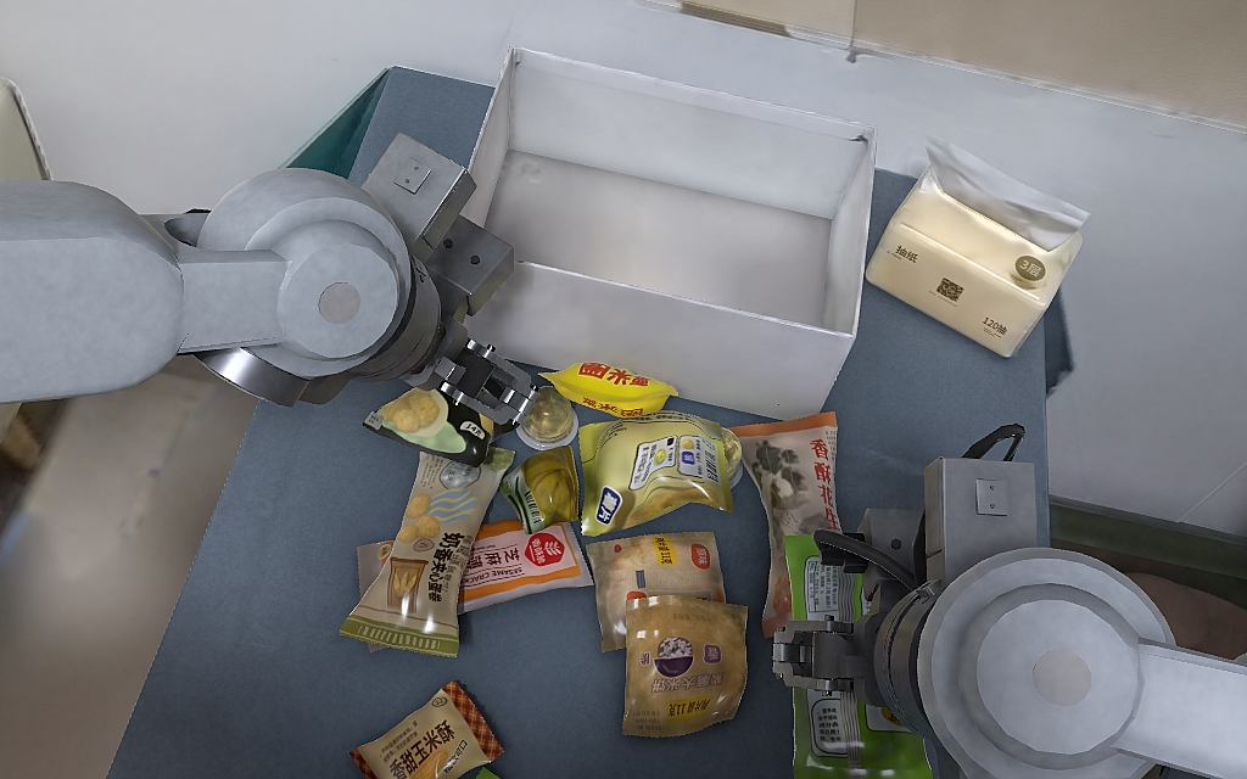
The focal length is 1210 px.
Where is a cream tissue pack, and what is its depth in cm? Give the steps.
Location: (960, 222)
Edge pixels: (897, 209), (1056, 290)
Apparent size = √((1056 - 897)² + (290 - 209)²) = 178 px
Real size ≈ 13.6 cm
Distance from the camera = focal length × real size / apparent size = 1210 × 13.6 / 178 = 92.4 cm
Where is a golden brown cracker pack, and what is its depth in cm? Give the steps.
Location: (672, 642)
Edge pixels: (684, 734), (687, 597)
Apparent size = √((687 - 684)² + (734 - 597)²) = 137 px
Real size ≈ 8.8 cm
Distance from the camera = focal length × real size / apparent size = 1210 × 8.8 / 137 = 77.7 cm
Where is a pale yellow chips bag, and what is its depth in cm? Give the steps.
Location: (638, 466)
Edge pixels: (584, 480), (724, 456)
Apparent size = √((724 - 584)² + (480 - 456)²) = 142 px
Real size ≈ 10.3 cm
Distance from the camera = focal length × real size / apparent size = 1210 × 10.3 / 142 = 87.8 cm
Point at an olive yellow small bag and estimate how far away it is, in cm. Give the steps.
Location: (551, 476)
Edge pixels: (508, 502), (578, 479)
Apparent size = √((578 - 508)² + (502 - 479)²) = 74 px
Real size ≈ 5.3 cm
Distance from the camera = focal length × real size / apparent size = 1210 × 5.3 / 74 = 86.7 cm
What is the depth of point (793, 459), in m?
0.869
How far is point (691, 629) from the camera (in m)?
0.801
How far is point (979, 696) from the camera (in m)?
0.421
